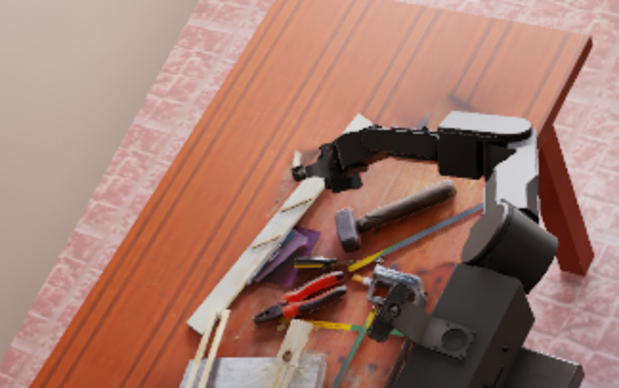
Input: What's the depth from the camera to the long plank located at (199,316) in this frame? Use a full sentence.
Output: Looking through the camera, the long plank located at (199,316) is about 2.86 m away.
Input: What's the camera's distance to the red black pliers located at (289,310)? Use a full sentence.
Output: The camera sees the red black pliers located at (289,310) at a depth of 2.79 m.
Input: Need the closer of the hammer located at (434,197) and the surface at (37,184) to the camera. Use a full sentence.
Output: Comparing how far the hammer located at (434,197) and the surface at (37,184) are from the camera, the nearer is the hammer located at (434,197).
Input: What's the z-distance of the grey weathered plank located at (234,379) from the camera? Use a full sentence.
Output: Looking through the camera, the grey weathered plank located at (234,379) is about 2.72 m away.
